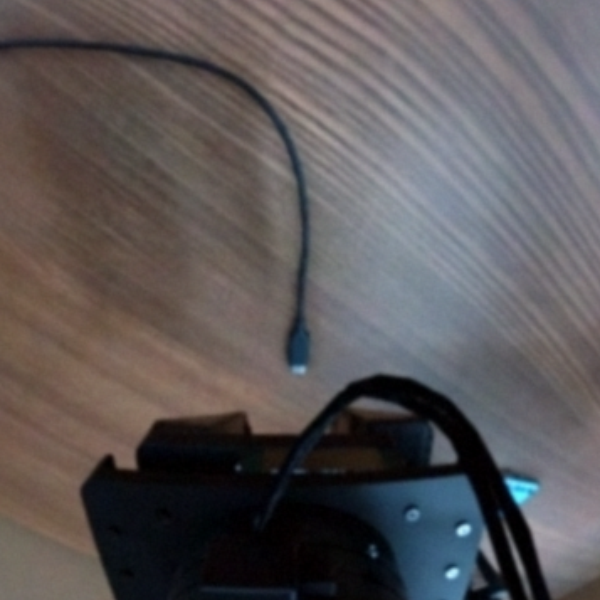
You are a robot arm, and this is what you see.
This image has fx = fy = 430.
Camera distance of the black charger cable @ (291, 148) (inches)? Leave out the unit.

7.5

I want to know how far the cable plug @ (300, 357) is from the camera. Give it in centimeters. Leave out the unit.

25.2

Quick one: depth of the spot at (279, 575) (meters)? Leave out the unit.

0.061

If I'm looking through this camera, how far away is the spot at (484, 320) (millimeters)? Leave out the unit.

249

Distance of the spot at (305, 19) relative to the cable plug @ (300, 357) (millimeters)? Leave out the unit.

180

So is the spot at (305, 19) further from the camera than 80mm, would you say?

yes

